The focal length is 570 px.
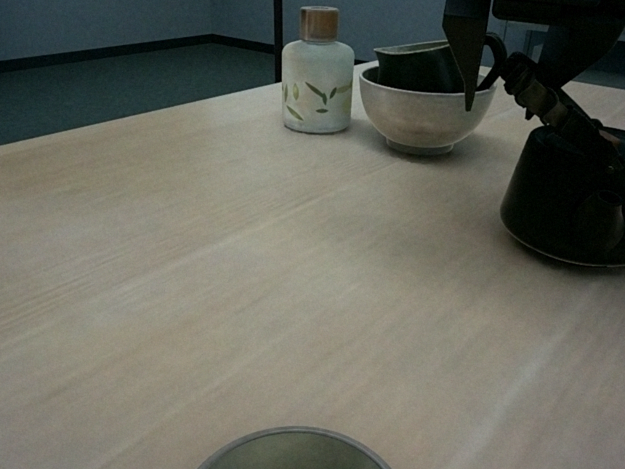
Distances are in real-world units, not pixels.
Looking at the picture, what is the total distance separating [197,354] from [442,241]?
172 mm

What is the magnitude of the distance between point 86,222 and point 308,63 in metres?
0.246

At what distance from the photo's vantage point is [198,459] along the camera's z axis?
199 millimetres

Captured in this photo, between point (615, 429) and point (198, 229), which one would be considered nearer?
point (615, 429)

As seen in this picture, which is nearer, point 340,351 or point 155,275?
point 340,351

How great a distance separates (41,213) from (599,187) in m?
0.334

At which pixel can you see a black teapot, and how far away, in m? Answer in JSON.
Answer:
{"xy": [600, 211], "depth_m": 0.280}

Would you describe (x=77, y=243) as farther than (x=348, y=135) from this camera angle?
No

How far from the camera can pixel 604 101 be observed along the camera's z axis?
683 millimetres

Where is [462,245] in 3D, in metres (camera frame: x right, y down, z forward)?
(0.092, 0.007, 0.346)

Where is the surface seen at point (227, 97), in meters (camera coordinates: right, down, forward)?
(-0.096, -0.155, 0.647)

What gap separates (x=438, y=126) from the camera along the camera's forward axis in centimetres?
45.4

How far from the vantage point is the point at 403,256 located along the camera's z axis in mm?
332

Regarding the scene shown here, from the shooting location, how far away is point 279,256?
1.076 feet

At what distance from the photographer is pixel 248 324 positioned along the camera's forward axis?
269mm

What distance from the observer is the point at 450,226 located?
0.369m

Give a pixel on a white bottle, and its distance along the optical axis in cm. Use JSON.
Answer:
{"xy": [328, 100], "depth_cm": 51.9}

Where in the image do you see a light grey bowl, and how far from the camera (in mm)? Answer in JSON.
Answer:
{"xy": [421, 129], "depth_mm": 458}

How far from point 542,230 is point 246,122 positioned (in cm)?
32.9

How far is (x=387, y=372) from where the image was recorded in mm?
241
